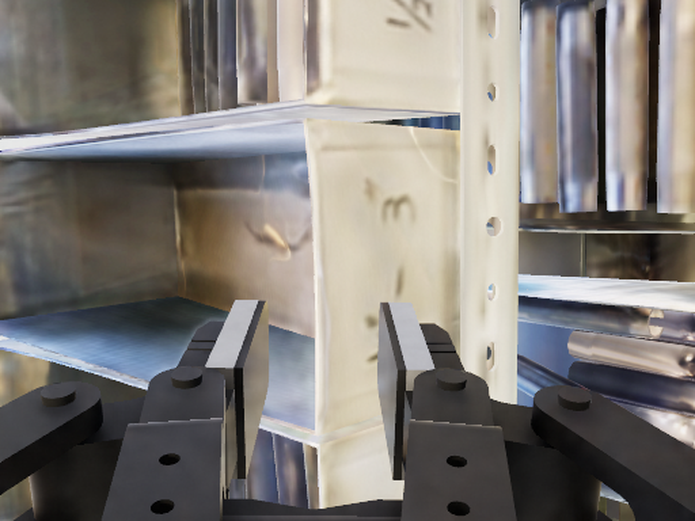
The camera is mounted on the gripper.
Relative to the camera, the point at [22, 383] sits at a depth of 44.6 cm.
Of the point at [80, 485] and the point at [420, 101], the one in front from the camera's view is the point at [80, 485].
A straight line from the point at [420, 101] to the point at [650, 18] would be 25.3 cm long.
